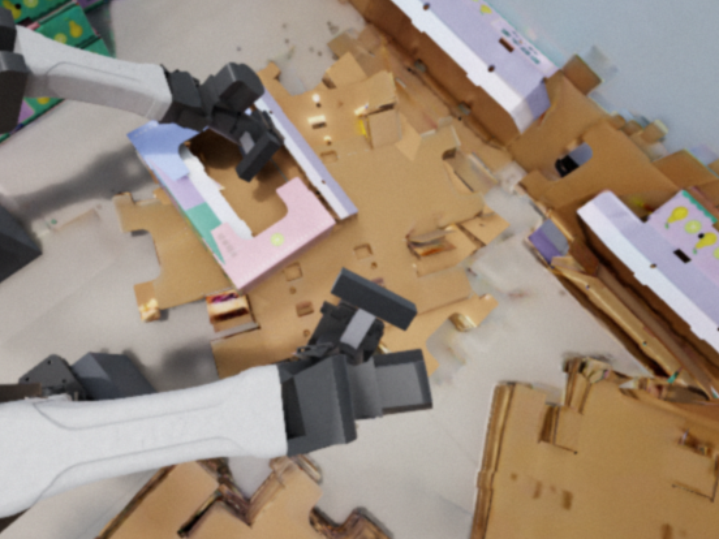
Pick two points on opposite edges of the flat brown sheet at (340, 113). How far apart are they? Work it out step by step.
Physical span ≈ 12.9 cm
Edge pixels: (334, 88), (346, 137)
Span in the image = sqrt((346 - 334)^2 + (137 - 88)^2) = 50 px
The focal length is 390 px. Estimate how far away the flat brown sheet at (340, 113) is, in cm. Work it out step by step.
Distance = focal length * physical span / span in the image = 390 * 12.9 / 50 = 100.6 cm
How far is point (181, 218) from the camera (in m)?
0.88
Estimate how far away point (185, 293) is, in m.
0.84
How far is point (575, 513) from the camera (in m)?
0.85
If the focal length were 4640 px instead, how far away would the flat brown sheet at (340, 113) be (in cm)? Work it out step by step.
Distance = focal length * physical span / span in the image = 4640 * 12.9 / 50 = 1197.1 cm
